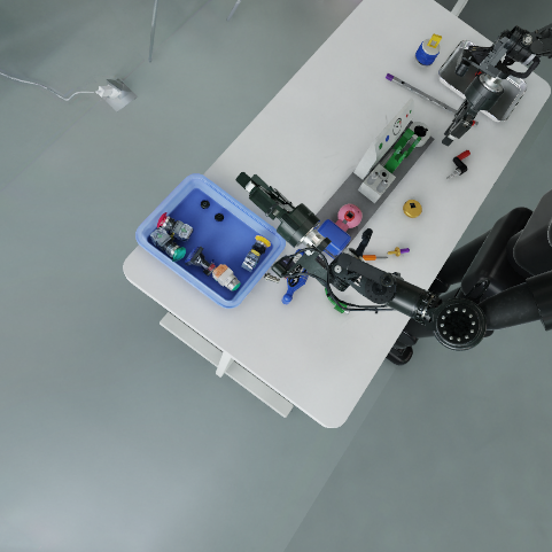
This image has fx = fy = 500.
How far is the green push button switch at <166, 243> from where the picture was taken in m? 1.11
Depth estimate for the surface at <274, 29>, please. Use m. 2.28
Report the point-to-point distance between the surface at <286, 375> and the surface at <464, 192>. Use m. 0.68
Give the depth of the surface at <282, 461> relative to the camera. Use m. 1.75
Tell me the distance from the viewpoint to the surface at <464, 192>. Use m. 1.30
